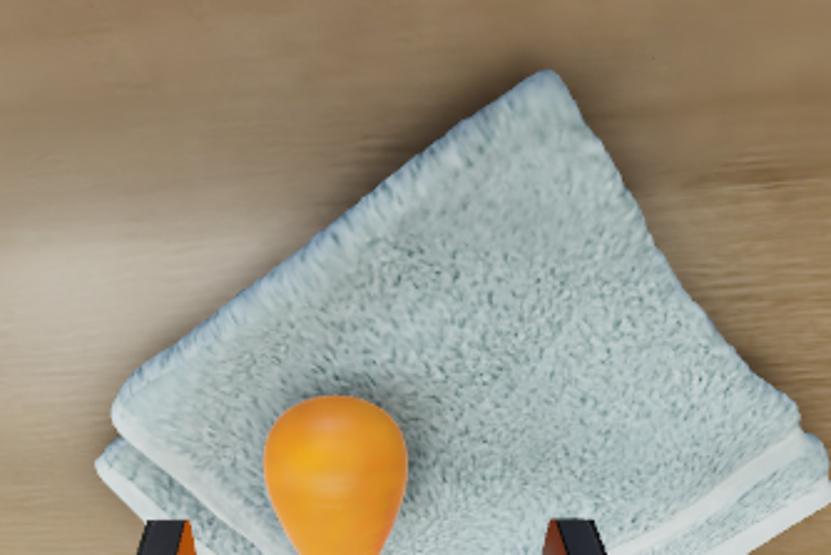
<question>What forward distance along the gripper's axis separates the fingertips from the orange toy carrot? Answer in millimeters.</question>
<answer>The orange toy carrot is 42 millimeters ahead.</answer>
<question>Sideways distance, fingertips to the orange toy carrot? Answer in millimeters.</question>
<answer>For the orange toy carrot: 7 millimeters to the left.</answer>
